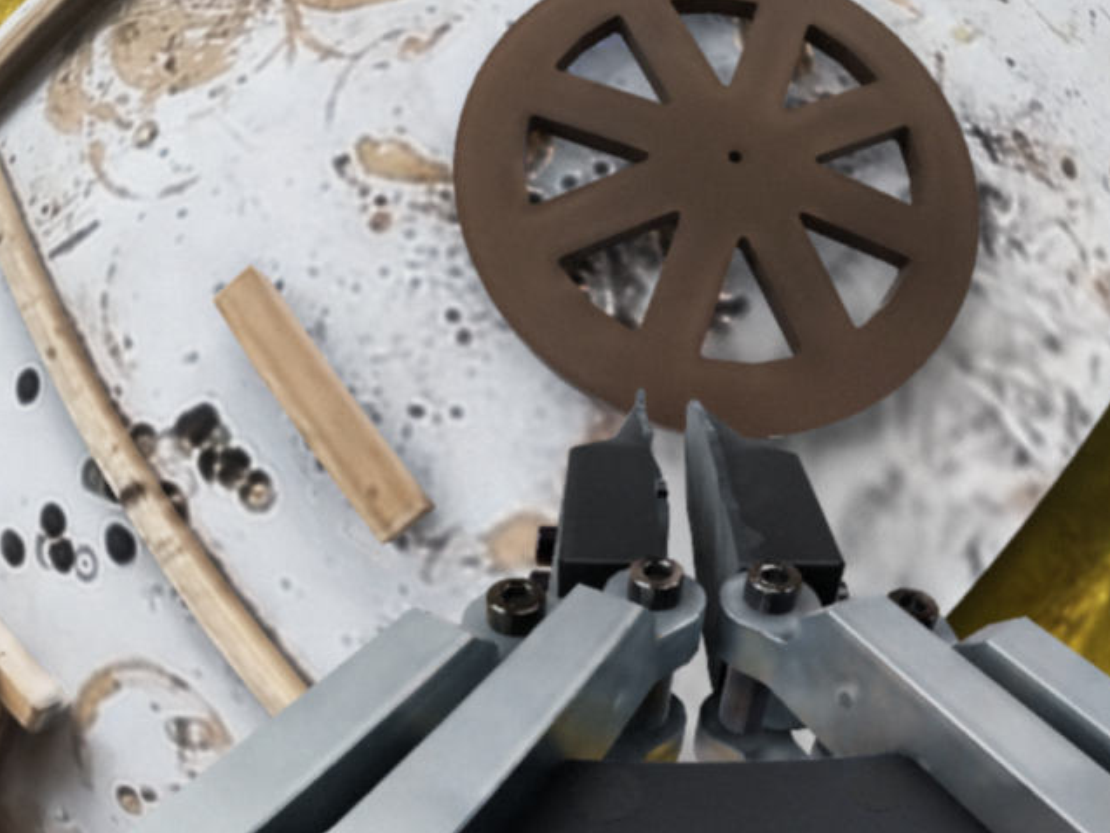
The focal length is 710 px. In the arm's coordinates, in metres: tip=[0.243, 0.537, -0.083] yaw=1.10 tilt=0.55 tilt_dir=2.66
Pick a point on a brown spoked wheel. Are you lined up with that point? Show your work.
Brown spoked wheel: at (711, 157)
Where the gripper would land: (656, 413)
Error right in the image ≈ 0.011 m
Error up in the image ≈ 0.060 m
Image right, in the arm's axes = (cos(yaw), sin(yaw)) = (cos(1.10), sin(1.10)) = (0.454, 0.891)
Image up, in the arm's axes = (-sin(yaw), cos(yaw)) = (-0.891, 0.454)
Move = error right × image right + error up × image up = 0.011 × (0.454, 0.891) + 0.060 × (-0.891, 0.454) = (-0.048, 0.037) m
New position = tip + move = (0.243, 0.537) + (-0.048, 0.037) = (0.195, 0.574) m
Distance to move = √((-0.048)² + 0.037²) = 0.061 m
Lined up (within 0.02 m)? 0.061 ≥ 0.02, so no
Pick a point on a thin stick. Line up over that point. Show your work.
Thin stick: at (77, 396)
Where the gripper would land: (656, 413)
Error right in the image ≈ -0.144 m
Error up in the image ≈ -0.002 m
Image right, in the arm's axes = (cos(yaw), sin(yaw)) = (cos(1.10), sin(1.10)) = (0.454, 0.891)
Image up, in the arm's axes = (-sin(yaw), cos(yaw)) = (-0.891, 0.454)
Move = error right × image right + error up × image up = -0.144 × (0.454, 0.891) + (-0.002) × (-0.891, 0.454) = (-0.064, -0.129) m
New position = tip + move = (0.243, 0.537) + (-0.064, -0.129) = (0.179, 0.408) m
Distance to move = √((-0.064)² + (-0.129)²) = 0.144 m
Lined up to begin with (within 0.02 m)? 0.144 ≥ 0.02, so no
